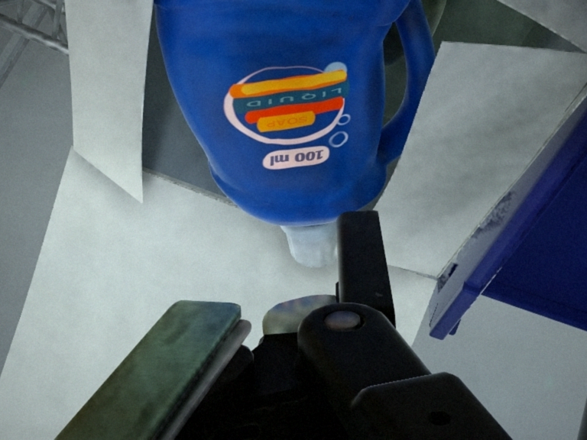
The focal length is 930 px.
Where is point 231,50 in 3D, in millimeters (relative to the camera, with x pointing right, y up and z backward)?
(-16, 43, -238)

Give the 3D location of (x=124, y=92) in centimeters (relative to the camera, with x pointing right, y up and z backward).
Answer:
(-4.8, 3.6, -26.6)

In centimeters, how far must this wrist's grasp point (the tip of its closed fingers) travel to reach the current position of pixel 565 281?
28.3

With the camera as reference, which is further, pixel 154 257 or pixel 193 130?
pixel 154 257

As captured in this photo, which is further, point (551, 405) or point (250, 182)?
point (551, 405)

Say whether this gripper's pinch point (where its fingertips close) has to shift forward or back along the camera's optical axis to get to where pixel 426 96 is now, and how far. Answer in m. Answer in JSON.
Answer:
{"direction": "forward", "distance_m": 0.067}

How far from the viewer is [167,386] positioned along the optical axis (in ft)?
0.344

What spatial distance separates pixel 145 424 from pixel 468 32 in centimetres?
23.1

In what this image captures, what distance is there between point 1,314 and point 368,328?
976 mm

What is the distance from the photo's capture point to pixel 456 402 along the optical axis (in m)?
0.098

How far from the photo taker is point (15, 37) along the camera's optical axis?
119.2 centimetres

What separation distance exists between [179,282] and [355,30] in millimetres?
137

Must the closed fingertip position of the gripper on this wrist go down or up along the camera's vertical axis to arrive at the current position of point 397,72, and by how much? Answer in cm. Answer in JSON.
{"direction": "up", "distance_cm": 5.8}

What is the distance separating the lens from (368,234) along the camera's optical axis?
0.507 feet

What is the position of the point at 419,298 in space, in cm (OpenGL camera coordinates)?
(4.5, -2.8, -32.8)

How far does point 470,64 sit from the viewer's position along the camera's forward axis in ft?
0.759

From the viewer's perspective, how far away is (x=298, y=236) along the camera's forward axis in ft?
0.998

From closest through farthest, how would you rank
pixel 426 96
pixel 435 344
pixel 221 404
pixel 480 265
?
pixel 221 404 → pixel 426 96 → pixel 480 265 → pixel 435 344

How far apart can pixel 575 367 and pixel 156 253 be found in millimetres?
992

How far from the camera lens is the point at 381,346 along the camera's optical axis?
11.7 cm

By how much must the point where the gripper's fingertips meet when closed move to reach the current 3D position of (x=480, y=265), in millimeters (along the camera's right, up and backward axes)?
(26, -10, -150)

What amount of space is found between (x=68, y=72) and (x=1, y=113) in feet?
0.344

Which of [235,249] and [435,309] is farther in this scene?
[435,309]

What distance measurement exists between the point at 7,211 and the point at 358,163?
2.918 ft

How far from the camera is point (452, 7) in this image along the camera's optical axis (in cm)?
29.5

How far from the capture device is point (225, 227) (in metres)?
0.334

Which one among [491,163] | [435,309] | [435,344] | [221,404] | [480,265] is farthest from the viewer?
[435,344]
